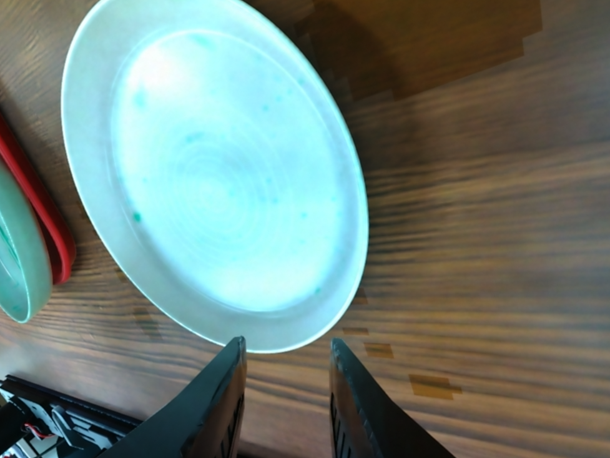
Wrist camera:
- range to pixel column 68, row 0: 6.5 in
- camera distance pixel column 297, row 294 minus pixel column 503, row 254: 2.0 in
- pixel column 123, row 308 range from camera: 11.1 in
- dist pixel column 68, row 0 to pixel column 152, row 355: 10.9 in
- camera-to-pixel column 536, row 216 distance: 4.4 in
